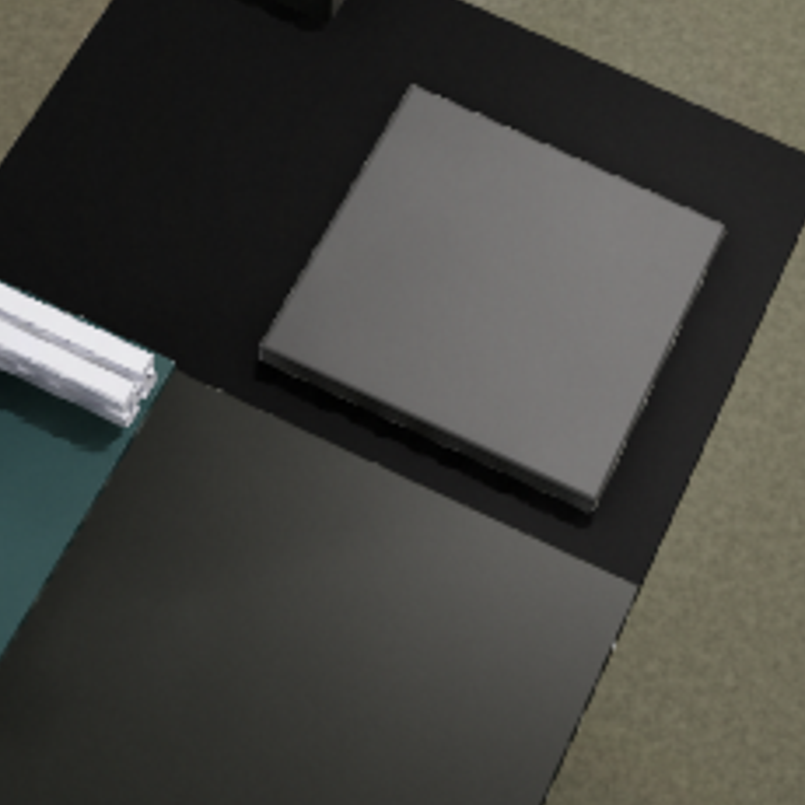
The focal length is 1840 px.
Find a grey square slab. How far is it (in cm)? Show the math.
Location: (481, 246)
Opposite edges: (332, 217), (660, 370)
Span in pixels = sqrt((660 - 332)^2 + (370 - 217)^2) = 362 px
Real span ≈ 25.0 cm
Depth = focal length * real span / span in pixels = 1840 * 25.0 / 362 = 127.1 cm
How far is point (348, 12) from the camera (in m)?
1.366
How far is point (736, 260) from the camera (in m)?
1.319
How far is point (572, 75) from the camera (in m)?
1.365
